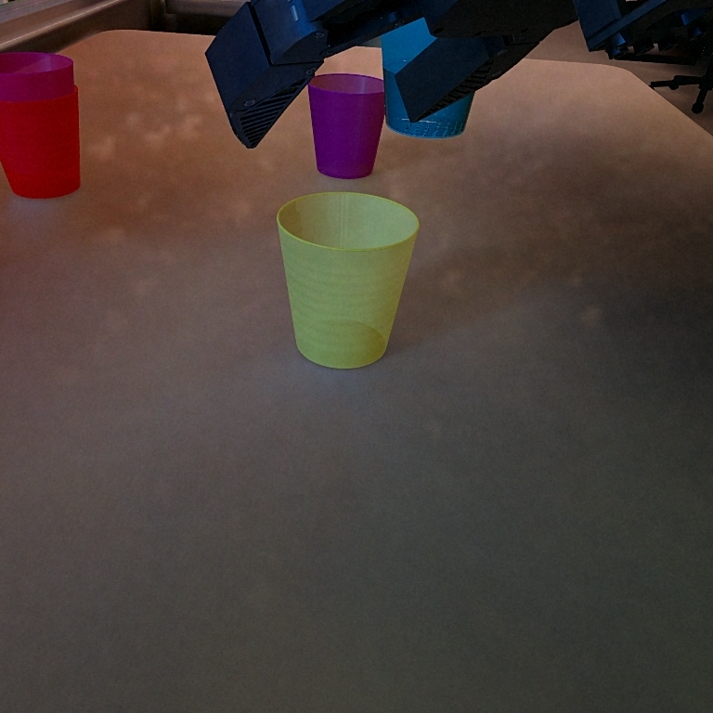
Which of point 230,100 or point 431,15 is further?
point 230,100

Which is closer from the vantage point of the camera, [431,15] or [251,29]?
[431,15]

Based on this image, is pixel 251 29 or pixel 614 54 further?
pixel 251 29

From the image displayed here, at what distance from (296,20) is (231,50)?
0.035 metres

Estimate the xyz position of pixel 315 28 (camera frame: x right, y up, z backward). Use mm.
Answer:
(-14, 110, -226)

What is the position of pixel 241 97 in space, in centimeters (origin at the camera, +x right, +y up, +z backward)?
(-4.4, 9.9, -25.8)

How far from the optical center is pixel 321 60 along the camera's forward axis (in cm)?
25.2

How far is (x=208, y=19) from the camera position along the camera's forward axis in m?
1.738

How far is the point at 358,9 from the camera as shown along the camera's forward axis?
22.9 cm

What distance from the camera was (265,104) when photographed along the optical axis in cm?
27.2

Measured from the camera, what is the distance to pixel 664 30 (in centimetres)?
19.0

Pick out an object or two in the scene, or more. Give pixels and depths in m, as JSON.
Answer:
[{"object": "yellow plastic cup", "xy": [323, 252], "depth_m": 0.336}, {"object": "purple plastic cup", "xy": [345, 143], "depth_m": 0.616}, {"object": "red plastic cup", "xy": [34, 150], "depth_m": 0.533}, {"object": "pink plastic cup", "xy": [54, 72], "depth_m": 0.511}]

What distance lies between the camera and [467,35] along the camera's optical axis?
0.236 metres

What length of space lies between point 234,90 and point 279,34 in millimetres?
32

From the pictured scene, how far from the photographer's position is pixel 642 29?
182mm

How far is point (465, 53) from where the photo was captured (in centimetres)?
32.2

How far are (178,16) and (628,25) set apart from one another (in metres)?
1.584
